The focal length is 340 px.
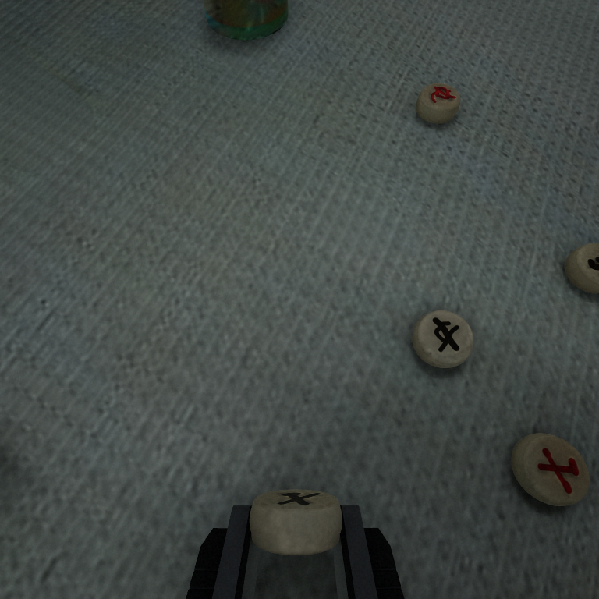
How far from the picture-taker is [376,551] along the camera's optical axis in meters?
0.089

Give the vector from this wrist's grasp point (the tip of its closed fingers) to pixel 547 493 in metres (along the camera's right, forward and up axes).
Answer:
(0.093, 0.029, -0.001)

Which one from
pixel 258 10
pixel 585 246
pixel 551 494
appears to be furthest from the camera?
pixel 258 10

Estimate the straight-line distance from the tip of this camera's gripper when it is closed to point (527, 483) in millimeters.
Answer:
94

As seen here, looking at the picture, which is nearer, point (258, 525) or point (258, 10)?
point (258, 525)

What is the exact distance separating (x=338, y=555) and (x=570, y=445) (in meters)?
0.104

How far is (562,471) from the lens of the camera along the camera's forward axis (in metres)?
0.128

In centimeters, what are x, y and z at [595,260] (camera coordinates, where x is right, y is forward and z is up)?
(14.2, 16.2, 1.9)

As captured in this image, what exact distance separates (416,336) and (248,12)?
0.236 metres

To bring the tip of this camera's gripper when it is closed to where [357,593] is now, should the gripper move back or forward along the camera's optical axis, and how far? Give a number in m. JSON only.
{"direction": "back", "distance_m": 0.020}

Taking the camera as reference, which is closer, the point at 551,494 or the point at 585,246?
the point at 551,494

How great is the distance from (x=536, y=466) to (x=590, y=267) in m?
0.098

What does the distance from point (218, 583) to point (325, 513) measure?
0.029 m

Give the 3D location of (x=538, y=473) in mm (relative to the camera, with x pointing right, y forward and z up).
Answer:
(90, 128, -66)

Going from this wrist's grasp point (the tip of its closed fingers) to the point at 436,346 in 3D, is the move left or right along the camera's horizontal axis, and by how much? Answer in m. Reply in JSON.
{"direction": "right", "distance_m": 0.060}

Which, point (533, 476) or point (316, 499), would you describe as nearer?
point (316, 499)

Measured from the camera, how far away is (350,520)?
93 mm

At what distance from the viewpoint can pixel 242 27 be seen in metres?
0.232

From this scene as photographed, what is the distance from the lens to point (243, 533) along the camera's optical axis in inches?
3.51

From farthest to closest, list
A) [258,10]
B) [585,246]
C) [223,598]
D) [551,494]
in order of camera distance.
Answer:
1. [258,10]
2. [585,246]
3. [551,494]
4. [223,598]

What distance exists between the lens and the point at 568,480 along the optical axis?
12.7 cm

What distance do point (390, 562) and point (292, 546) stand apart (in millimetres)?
26

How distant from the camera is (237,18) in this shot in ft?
0.747

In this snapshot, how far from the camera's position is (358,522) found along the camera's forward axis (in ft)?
0.302

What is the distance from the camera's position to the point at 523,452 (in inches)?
5.19

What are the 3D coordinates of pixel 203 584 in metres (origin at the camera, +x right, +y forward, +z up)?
(-0.023, 0.082, -0.069)

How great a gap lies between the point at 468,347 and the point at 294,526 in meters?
0.103
